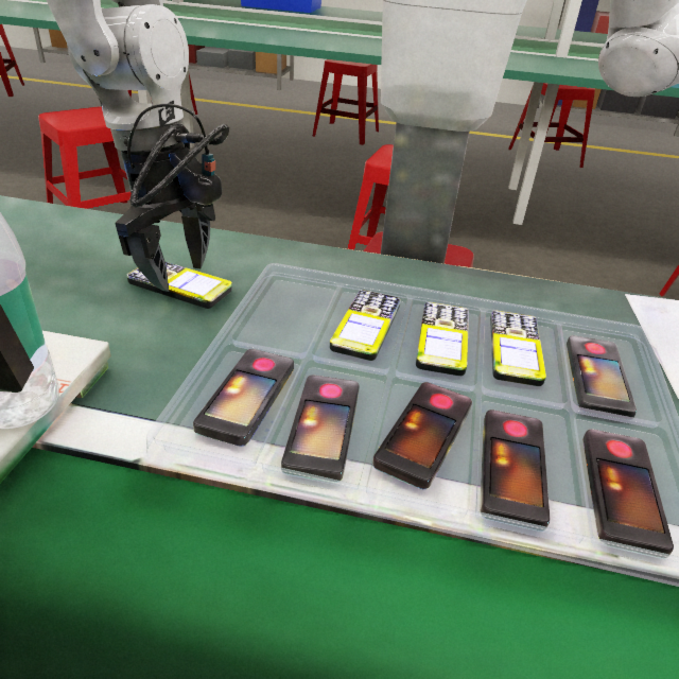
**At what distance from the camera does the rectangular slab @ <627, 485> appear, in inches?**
About 19.7in.

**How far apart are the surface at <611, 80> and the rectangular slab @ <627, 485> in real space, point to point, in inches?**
About 24.4in.

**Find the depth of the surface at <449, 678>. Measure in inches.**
About 15.2in.

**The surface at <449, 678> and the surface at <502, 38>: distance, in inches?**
About 26.4in.

